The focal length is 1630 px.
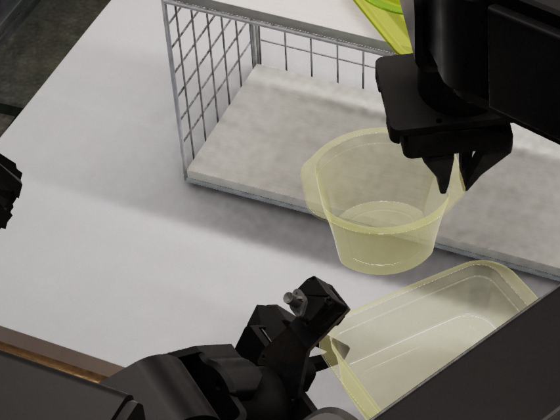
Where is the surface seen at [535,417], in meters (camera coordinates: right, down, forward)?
(0.094, 0.076, 0.596)

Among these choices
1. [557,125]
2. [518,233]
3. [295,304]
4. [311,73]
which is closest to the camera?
[557,125]

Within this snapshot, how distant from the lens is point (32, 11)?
2565mm

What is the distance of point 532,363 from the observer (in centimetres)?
62.1

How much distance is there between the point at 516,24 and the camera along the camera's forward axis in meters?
0.86

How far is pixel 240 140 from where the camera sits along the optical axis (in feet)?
4.51

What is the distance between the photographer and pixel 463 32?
907 mm

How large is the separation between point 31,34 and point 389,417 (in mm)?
1992

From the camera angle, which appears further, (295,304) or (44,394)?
(295,304)

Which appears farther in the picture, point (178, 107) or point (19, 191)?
point (178, 107)

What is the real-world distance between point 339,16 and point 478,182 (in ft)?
0.71

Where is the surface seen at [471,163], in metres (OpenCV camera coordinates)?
(0.128, -0.031, 1.081)

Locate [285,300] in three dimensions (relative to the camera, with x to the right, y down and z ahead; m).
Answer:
(0.004, 0.057, 1.028)

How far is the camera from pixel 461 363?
2.064 feet

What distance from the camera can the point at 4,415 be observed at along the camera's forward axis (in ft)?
1.92

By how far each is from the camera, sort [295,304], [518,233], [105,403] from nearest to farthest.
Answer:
[105,403], [295,304], [518,233]

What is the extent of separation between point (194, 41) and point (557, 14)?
51.2cm

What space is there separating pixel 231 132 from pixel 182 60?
109mm

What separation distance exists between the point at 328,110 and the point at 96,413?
2.742 feet

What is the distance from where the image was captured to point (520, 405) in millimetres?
603

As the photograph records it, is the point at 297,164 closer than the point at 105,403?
No

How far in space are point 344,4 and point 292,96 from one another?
22.1cm

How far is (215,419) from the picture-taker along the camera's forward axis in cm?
101.5
